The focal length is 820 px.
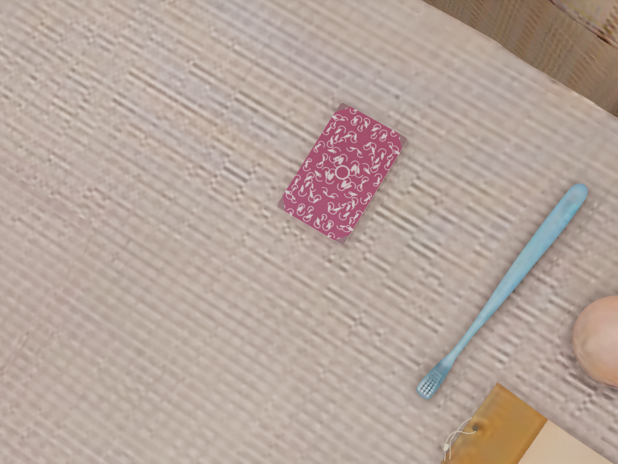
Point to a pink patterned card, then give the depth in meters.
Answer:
(345,159), 0.610 meters

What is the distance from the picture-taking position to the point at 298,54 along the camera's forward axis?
24.91 inches

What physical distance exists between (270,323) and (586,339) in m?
0.219

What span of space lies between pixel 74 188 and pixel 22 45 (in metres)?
0.127

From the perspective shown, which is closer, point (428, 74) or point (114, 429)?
point (114, 429)

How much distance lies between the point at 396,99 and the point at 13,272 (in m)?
0.315

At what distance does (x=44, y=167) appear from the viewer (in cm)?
62.4

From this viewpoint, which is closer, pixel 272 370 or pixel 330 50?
pixel 272 370

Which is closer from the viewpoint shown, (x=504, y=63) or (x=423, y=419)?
(x=423, y=419)

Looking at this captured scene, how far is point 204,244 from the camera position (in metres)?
0.606

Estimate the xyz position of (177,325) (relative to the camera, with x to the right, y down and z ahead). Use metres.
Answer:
(-0.095, 0.068, 0.595)

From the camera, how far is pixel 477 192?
1.981 ft

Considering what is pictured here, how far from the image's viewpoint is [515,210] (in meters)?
0.600

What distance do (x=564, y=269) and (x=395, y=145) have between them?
0.498 feet

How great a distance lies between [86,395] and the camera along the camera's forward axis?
588 mm

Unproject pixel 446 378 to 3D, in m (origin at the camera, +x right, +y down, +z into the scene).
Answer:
(0.097, 0.103, 0.578)

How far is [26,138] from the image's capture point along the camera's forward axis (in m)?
0.630

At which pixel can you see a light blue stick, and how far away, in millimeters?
[515,277], 581 millimeters

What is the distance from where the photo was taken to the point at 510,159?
608mm
